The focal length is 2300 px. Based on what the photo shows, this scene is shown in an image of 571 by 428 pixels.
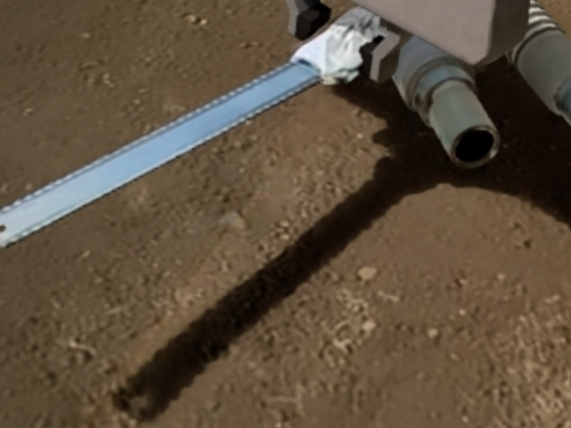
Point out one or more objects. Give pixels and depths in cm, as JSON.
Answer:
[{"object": "hand saw", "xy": [340, 57], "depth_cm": 119.8}]

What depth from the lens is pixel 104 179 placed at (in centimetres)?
107.7

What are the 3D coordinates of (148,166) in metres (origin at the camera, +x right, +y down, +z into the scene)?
(-0.065, -0.022, 1.093)

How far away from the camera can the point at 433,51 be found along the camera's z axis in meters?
1.31

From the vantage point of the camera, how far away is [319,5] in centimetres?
122.9

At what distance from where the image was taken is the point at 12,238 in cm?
102.4

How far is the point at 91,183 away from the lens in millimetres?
1073

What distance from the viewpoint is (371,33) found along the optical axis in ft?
3.99

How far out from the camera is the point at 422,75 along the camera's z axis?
1.31 metres

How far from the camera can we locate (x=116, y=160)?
1094 millimetres

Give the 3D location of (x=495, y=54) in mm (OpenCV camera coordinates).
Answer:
(104, -79, 1136)
